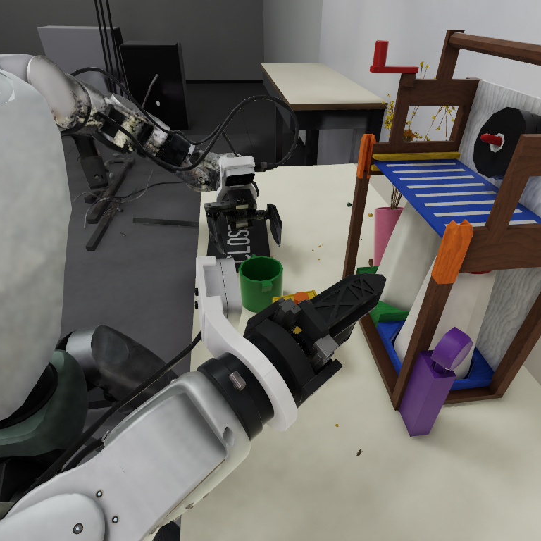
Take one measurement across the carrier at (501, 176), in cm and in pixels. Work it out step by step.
Physical size ≈ 33.8 cm
Endpoints: (472, 401), (519, 41)
Size in pixels = sqrt((519 - 472)^2 + (401 - 41)^2) = 363 px
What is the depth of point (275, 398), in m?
0.198
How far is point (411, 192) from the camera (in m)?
0.359
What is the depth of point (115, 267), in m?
1.859
